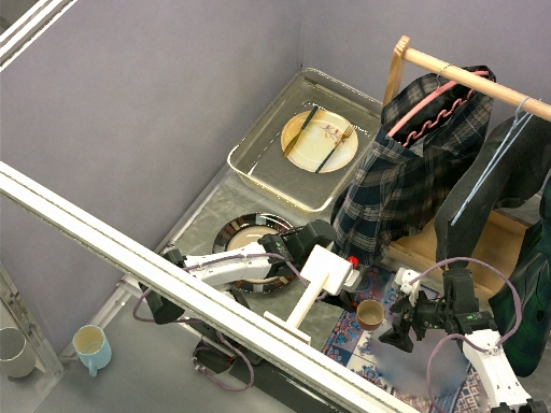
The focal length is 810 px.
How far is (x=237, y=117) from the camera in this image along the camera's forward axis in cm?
211.5

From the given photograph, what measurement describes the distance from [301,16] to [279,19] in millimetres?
142

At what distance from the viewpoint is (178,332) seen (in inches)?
75.15

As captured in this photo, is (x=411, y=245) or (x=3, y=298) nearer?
(x=3, y=298)

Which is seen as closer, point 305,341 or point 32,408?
point 305,341

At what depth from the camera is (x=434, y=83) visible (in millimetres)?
1785

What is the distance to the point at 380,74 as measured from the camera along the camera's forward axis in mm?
2181

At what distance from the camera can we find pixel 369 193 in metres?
1.733

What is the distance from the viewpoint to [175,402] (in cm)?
182.2

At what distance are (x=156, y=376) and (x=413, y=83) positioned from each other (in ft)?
2.883

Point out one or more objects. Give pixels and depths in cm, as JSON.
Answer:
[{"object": "cream plate", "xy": [329, 136], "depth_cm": 220.5}, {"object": "small cup", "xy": [367, 317], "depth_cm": 179.3}, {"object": "light blue mug", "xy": [90, 340], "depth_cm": 186.6}, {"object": "pink hanger", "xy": [448, 84], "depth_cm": 168.3}, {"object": "utensil", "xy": [308, 118], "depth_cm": 221.1}, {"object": "plastic bin", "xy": [264, 153], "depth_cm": 218.1}]

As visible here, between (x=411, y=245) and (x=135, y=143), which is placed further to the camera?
(x=411, y=245)

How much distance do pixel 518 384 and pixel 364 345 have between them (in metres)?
0.535

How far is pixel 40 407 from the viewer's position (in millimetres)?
1816

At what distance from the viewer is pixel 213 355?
1896mm

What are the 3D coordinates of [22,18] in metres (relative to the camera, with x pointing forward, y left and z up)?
(1.255, 0.393, 0.291)

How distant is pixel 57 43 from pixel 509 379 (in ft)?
3.119

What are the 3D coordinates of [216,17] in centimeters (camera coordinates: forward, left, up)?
(172.7, 12.5, 40.3)
